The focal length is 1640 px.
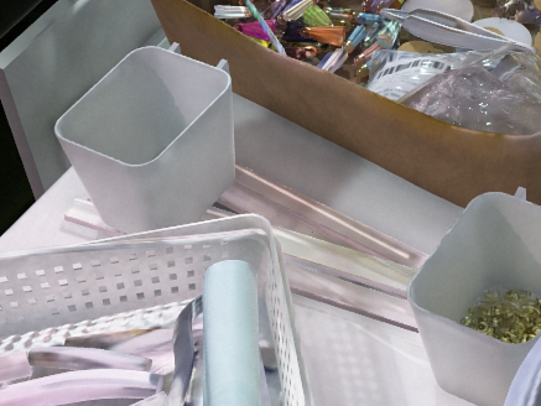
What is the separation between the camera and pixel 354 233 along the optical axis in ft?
3.297

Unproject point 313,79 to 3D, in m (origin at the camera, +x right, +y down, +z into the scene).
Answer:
(0.027, -0.076, 1.018)

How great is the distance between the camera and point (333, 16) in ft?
3.735

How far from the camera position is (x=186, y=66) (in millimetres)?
1023

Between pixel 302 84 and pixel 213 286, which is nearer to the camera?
pixel 213 286

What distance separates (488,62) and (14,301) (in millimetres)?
339

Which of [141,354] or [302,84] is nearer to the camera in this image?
[141,354]

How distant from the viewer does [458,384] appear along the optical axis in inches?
35.50

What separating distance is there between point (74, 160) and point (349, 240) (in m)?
0.174

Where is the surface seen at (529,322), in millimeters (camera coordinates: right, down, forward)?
(147, 68, 928)

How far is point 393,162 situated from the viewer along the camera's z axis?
103.1 cm

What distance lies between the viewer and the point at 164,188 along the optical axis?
0.976 m

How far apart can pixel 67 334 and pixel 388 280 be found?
0.192 meters

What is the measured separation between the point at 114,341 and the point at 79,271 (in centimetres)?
4.7

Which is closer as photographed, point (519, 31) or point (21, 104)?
point (519, 31)

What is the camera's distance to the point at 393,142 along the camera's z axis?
101.1 cm

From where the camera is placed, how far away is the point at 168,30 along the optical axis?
112.0cm
